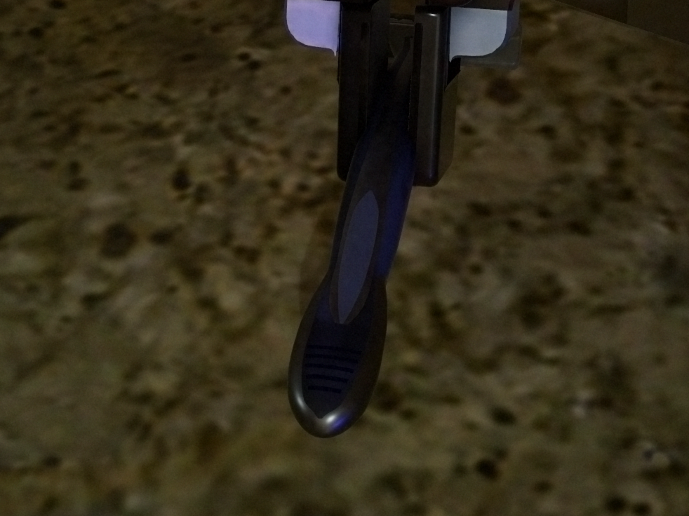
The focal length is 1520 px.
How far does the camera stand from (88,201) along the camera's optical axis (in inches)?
15.41

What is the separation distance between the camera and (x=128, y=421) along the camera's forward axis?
336 mm

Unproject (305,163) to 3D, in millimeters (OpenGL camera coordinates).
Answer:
(-10, 25, -397)

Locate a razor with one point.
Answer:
(323,355)

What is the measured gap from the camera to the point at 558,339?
34.6cm

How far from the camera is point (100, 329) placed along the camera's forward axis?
358mm

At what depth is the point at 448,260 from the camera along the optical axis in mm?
367

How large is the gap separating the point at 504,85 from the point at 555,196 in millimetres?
48

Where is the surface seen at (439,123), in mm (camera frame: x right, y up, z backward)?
(19, 27, -309)

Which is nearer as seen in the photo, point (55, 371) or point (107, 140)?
point (55, 371)

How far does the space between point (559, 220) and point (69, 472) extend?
13.5cm

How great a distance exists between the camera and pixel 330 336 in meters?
0.28

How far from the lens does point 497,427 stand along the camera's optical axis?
0.33 m

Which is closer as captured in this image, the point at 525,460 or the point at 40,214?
the point at 525,460

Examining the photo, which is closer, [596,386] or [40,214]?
[596,386]

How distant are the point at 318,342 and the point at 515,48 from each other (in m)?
0.11

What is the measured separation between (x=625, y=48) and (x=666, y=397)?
130 millimetres

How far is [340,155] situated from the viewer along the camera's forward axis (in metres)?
0.32
